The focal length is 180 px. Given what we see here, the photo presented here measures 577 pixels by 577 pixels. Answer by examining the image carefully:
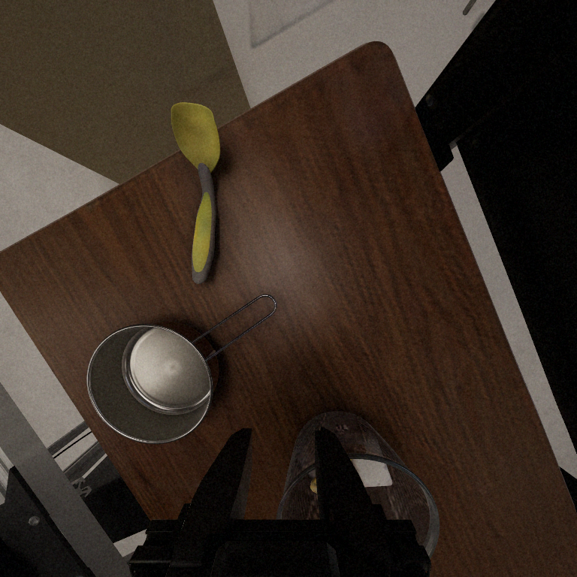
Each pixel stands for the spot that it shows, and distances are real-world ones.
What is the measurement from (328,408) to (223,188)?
226 millimetres

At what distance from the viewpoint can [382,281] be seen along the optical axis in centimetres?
16.1

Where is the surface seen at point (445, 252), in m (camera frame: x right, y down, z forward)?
(0.139, -0.031, 0.157)

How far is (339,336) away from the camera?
0.167 meters

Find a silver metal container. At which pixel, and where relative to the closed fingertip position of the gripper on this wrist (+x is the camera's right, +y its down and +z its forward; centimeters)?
[175,370], offset (-10.5, -1.2, 6.3)

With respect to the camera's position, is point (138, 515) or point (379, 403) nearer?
point (379, 403)

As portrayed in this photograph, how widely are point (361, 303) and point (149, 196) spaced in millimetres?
211

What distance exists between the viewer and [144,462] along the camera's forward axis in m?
0.184

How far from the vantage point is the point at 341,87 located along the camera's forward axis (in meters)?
0.145

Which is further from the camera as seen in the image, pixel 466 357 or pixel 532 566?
pixel 532 566

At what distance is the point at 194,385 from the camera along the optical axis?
6.76 inches

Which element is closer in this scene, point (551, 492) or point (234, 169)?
point (234, 169)

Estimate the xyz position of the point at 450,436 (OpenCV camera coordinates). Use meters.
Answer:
(0.159, 0.146, 0.175)

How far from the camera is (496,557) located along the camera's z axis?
18.8cm

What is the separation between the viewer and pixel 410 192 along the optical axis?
0.501ft

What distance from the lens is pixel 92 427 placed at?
0.592 ft

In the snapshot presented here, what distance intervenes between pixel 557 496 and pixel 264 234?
0.390 metres

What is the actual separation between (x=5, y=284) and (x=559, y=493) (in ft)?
1.893
